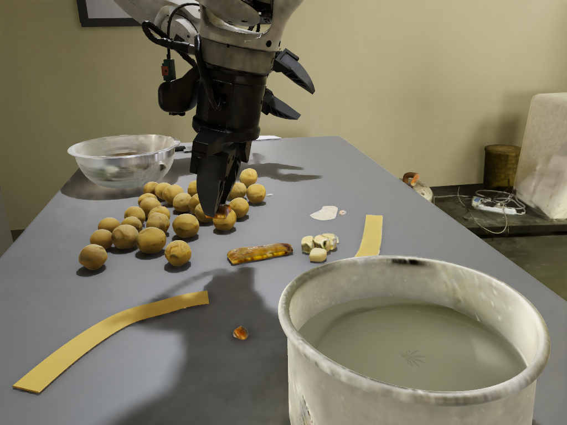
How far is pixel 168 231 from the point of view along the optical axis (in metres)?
0.712

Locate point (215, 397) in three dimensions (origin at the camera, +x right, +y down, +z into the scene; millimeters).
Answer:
(-55, 148, 388)

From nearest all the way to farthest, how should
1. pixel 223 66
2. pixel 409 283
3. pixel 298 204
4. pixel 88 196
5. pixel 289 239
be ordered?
pixel 409 283
pixel 223 66
pixel 289 239
pixel 298 204
pixel 88 196

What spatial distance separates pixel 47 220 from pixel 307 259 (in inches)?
16.84

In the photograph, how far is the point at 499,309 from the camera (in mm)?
371

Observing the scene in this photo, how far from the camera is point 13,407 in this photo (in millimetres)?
380

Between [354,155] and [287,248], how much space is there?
54.8 cm

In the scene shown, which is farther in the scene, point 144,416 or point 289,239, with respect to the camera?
point 289,239

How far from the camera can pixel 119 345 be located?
0.454m

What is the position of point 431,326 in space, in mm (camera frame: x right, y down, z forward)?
(118, 91, 388)

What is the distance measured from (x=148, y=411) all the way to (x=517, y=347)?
28.3 cm

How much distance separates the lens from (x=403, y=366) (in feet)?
1.125

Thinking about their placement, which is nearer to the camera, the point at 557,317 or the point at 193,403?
the point at 193,403

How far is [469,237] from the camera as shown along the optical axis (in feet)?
2.212

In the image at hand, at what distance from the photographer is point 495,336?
37.4 cm

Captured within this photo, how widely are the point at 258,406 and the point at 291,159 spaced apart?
30.12 inches

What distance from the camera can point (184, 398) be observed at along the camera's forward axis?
38.7cm
